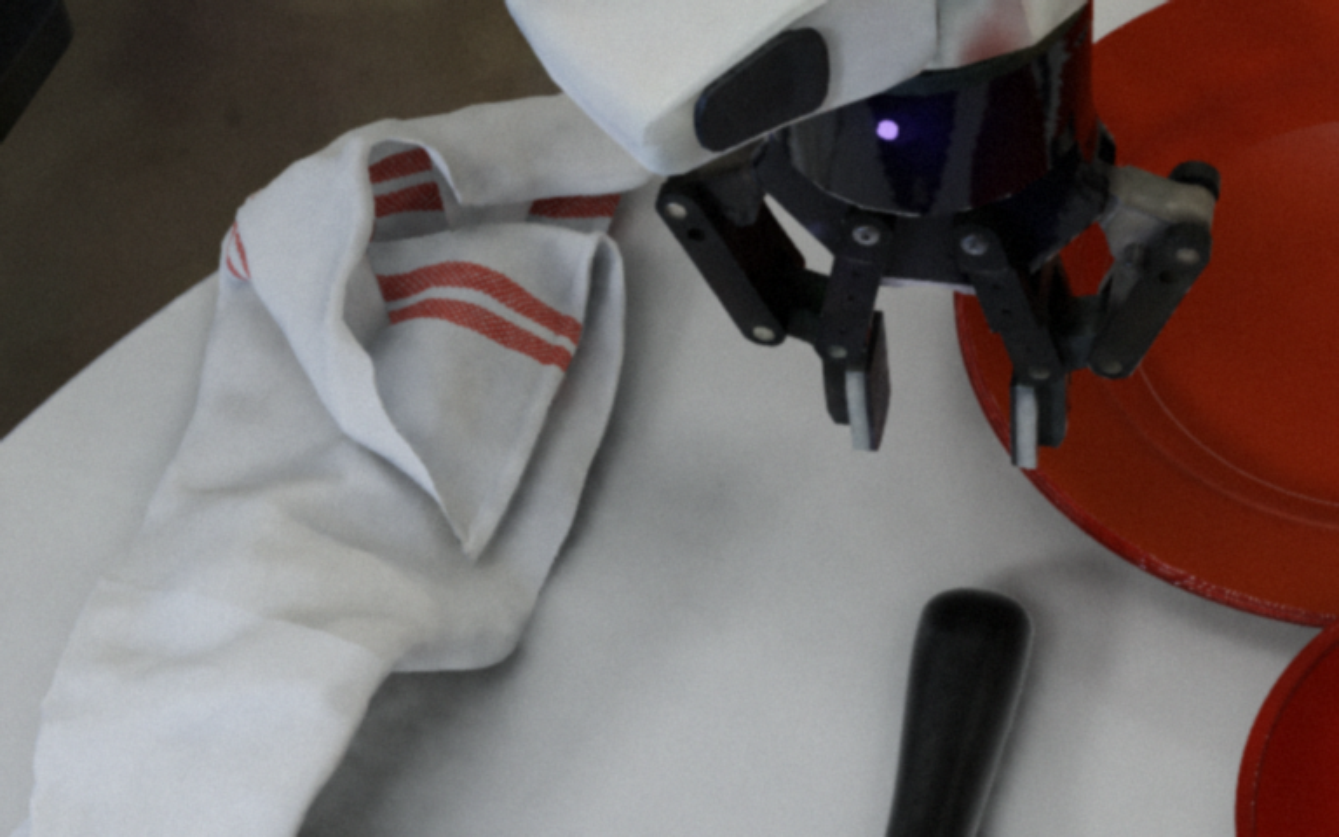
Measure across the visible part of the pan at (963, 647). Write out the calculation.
True size: about 3.1 cm
Edge pixels: (903, 707), (1011, 725)
Apparent size = sqrt((1011 - 903)^2 + (725 - 707)^2) = 109 px
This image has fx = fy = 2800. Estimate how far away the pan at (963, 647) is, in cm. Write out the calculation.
Depth = focal length * true size / apparent size = 2800 * 3.1 / 109 = 79.6 cm
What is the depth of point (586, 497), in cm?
86.4
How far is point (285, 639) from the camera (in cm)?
75.6
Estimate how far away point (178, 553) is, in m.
0.81
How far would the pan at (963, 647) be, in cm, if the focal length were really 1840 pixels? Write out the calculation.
Depth = focal length * true size / apparent size = 1840 * 3.1 / 109 = 52.3 cm
